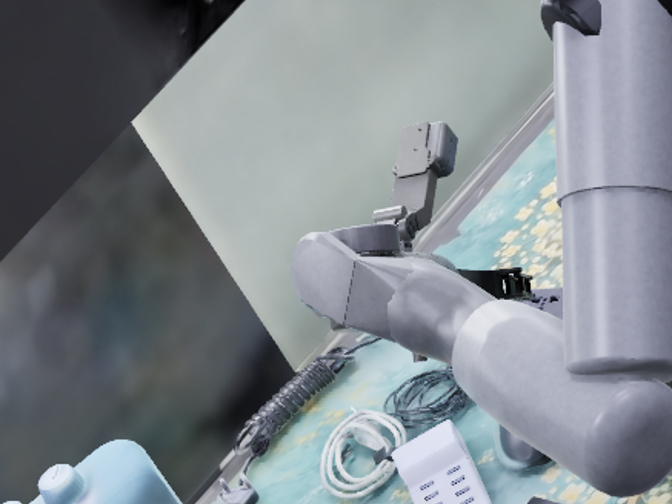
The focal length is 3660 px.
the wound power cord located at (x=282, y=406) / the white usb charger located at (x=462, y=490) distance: 0.27 m.
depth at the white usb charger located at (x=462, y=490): 3.06 m.
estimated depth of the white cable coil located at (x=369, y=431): 3.17 m.
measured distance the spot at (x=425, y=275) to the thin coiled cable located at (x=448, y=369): 0.48 m.
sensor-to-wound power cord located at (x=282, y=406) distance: 3.27 m.
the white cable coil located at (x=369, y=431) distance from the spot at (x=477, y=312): 0.52 m.
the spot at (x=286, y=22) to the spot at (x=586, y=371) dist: 0.81 m.
